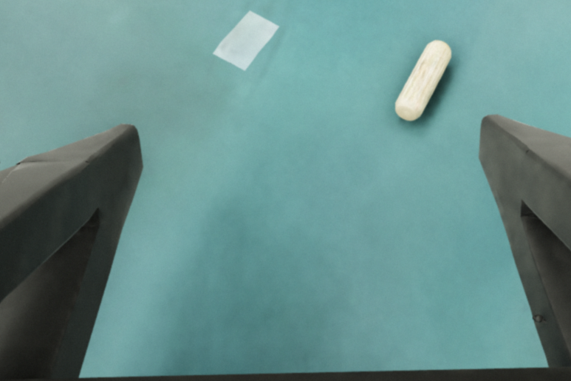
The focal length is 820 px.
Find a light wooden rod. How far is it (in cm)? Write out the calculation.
Location: (422, 71)
Edge pixels: (402, 119), (444, 42)
Apparent size = √((444 - 402)² + (119 - 42)²) = 88 px
True size ≈ 2.5 cm
Depth = focal length × true size / apparent size = 820 × 2.5 / 88 = 23.3 cm
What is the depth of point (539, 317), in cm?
13.6
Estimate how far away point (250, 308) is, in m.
0.19
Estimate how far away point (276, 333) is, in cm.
19.0
